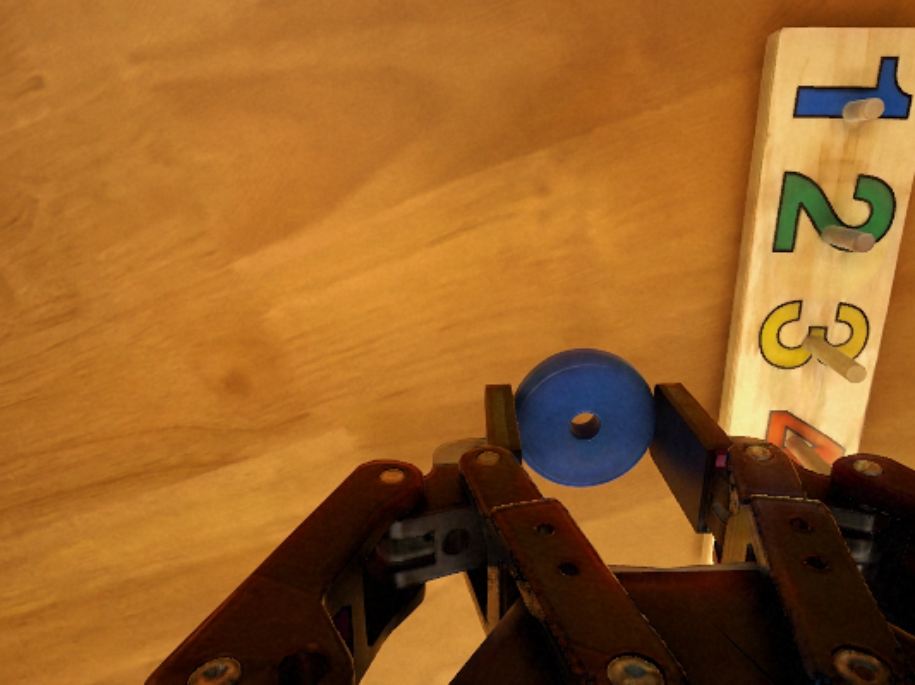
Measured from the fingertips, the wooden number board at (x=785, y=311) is 11 centimetres away.
